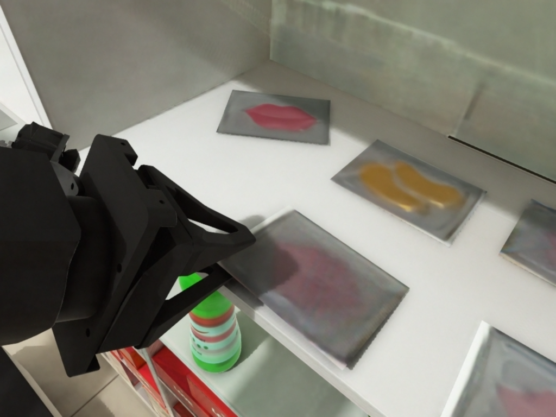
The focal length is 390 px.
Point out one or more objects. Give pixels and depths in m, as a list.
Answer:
- eye mask packet (439, 191): 0.337 m

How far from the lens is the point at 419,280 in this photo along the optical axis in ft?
0.908

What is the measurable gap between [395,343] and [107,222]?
7.12 inches

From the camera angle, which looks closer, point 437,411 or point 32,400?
point 437,411

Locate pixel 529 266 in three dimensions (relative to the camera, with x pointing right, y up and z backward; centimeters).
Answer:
(18.4, -4.2, -28.8)

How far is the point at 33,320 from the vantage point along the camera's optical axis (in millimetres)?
144

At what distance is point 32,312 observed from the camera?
14.2 cm

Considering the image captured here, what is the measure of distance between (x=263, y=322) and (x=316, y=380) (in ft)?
0.868

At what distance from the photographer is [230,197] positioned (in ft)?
1.066

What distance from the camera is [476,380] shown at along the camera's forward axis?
0.226 m

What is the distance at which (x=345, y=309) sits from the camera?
9.65 inches

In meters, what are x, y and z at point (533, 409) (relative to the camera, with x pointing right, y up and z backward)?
(0.140, -0.110, -0.216)

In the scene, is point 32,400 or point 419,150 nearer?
point 419,150

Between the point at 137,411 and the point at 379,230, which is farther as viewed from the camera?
the point at 137,411

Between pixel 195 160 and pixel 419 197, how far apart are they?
199 millimetres

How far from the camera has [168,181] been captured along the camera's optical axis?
21.6 cm

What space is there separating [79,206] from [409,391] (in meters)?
0.199

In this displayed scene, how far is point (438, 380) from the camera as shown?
0.749 ft
